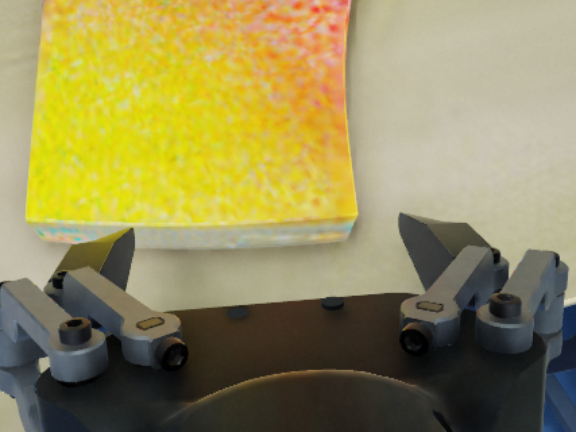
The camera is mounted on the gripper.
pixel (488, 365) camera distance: 120 mm
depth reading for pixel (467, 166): 311 mm
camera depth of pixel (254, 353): 128 mm
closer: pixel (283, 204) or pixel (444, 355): pixel (444, 355)
